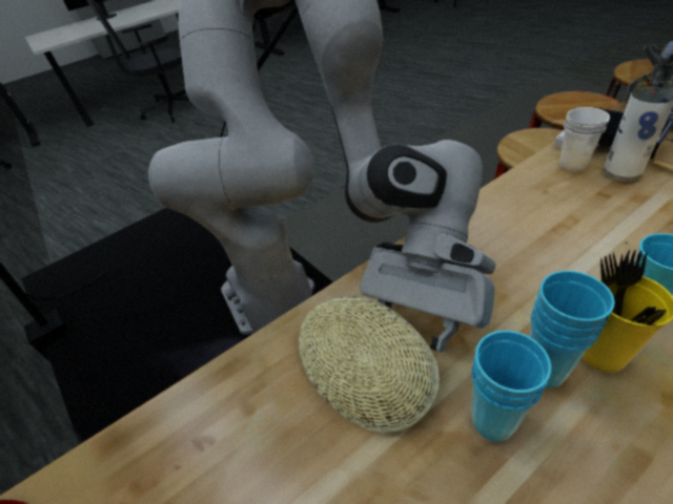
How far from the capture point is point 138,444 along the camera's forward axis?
0.58 m

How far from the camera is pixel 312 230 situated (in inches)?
94.46

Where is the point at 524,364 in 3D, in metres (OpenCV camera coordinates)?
(0.220, 0.132, 0.477)

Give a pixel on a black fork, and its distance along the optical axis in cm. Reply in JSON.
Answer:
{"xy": [611, 280], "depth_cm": 52.3}

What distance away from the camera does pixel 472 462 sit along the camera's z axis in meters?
0.51

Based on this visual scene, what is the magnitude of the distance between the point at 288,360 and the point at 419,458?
24.0 cm

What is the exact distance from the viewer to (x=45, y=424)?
1.72 metres

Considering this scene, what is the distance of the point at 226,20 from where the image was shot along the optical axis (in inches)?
22.83

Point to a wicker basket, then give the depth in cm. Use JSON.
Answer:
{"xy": [303, 341], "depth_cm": 61.3}

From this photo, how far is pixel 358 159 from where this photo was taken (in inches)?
26.40

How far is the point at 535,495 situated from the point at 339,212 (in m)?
2.09

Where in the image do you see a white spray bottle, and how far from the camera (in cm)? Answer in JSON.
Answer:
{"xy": [644, 108], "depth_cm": 76.2}

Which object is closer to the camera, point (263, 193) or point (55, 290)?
point (263, 193)

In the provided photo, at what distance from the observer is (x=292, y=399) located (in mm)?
600

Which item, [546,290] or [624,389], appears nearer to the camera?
[546,290]

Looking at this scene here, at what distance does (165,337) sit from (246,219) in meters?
0.35

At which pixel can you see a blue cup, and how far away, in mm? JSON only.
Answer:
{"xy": [590, 308], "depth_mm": 499}

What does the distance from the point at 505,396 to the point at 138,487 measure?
478 mm

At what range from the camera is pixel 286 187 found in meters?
0.60

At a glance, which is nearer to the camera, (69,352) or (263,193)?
(263,193)

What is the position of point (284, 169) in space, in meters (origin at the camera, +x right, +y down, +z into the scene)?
(-0.075, -0.119, 0.587)
